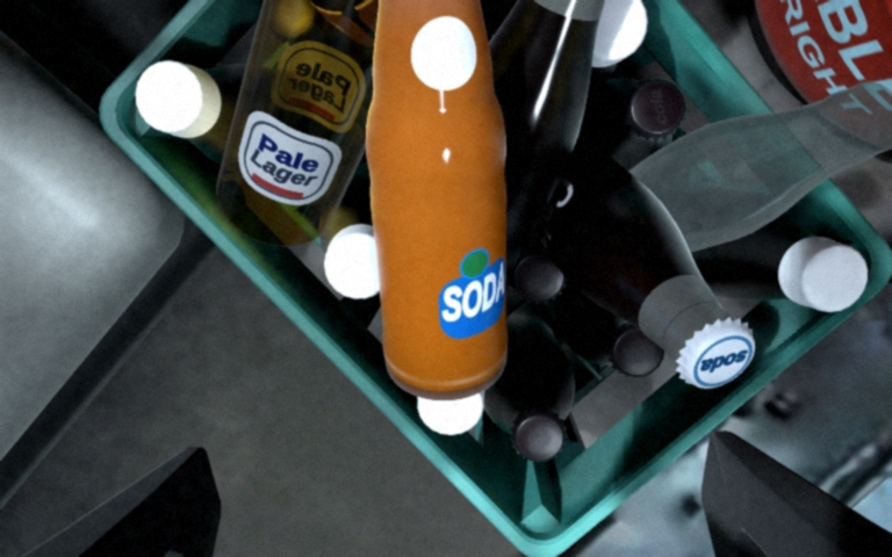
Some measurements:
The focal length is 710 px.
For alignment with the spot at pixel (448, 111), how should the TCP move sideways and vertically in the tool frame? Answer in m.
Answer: Left: 0.003 m; up: 0.017 m
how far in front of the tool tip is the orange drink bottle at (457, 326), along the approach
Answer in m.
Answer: 0.151 m
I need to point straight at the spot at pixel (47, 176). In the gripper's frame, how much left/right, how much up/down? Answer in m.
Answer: Left: 0.228 m; down: 0.059 m
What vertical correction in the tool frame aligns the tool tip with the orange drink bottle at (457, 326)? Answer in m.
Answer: Down: 0.070 m
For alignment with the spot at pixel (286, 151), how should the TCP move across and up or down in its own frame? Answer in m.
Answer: Left: 0.071 m; down: 0.014 m
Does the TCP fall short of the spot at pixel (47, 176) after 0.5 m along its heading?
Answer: No
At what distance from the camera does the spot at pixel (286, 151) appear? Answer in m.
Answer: 0.296 m
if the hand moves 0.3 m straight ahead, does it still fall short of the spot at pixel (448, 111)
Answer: No
